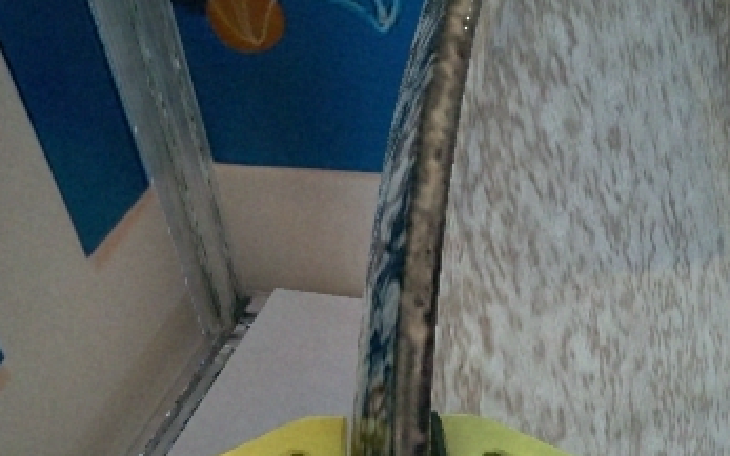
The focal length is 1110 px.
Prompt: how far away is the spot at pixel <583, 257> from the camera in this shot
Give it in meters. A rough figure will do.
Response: 0.17 m

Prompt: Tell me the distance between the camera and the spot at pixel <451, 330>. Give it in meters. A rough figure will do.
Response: 0.13 m

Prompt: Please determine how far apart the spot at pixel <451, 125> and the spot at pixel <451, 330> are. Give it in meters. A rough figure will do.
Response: 0.04 m

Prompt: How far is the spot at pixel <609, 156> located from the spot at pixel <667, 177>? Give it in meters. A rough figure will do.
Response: 0.04 m

